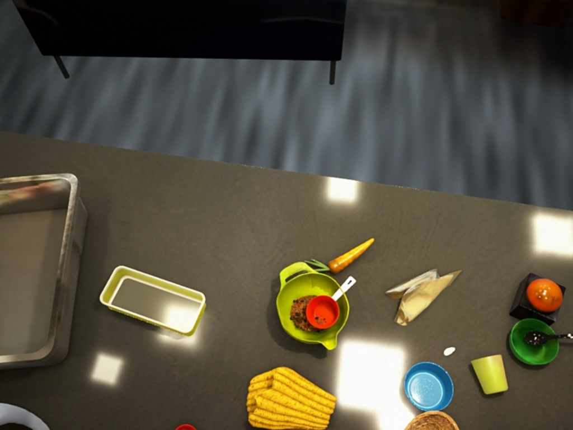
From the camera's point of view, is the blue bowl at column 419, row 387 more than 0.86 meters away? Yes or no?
yes

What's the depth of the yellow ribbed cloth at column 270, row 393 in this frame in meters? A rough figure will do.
1.3 meters

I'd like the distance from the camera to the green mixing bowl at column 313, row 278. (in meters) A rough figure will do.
1.5 meters

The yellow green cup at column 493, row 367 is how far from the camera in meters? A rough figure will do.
1.3 meters

